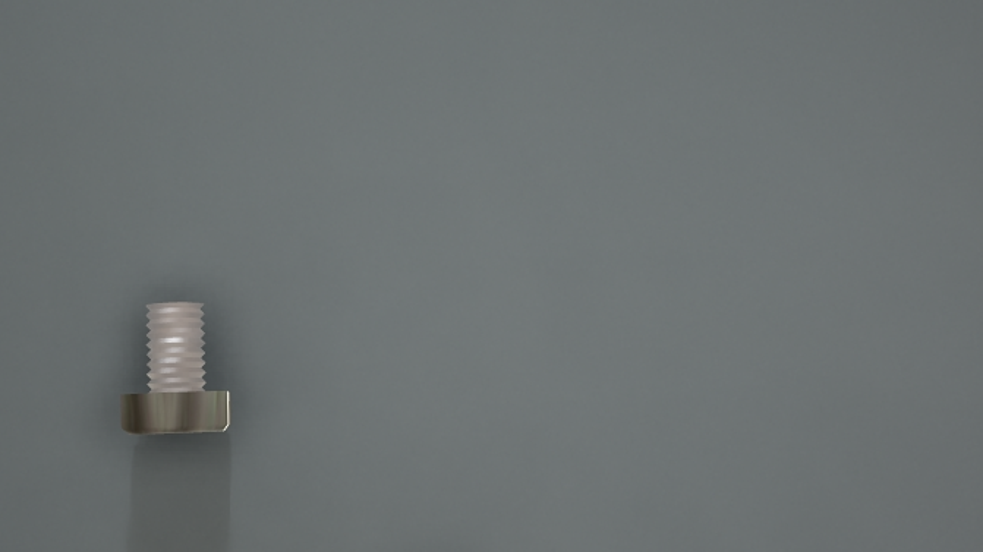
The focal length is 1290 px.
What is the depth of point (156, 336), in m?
0.13
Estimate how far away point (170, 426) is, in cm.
12.5
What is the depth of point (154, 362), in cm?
12.9
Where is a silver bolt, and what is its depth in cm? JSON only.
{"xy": [179, 337], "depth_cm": 12.9}
